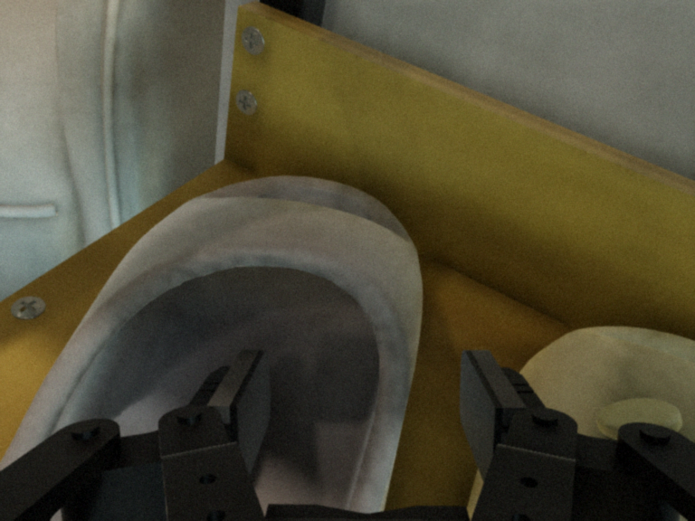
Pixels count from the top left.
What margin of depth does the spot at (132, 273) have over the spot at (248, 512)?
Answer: Around 6.5 centimeters
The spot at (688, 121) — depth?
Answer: Around 23.9 centimeters
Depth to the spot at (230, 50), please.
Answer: Around 33.0 centimeters
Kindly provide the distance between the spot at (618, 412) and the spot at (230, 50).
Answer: Around 28.8 centimeters
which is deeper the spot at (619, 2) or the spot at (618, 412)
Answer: The spot at (619, 2)
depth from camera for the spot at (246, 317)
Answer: Around 19.6 centimeters
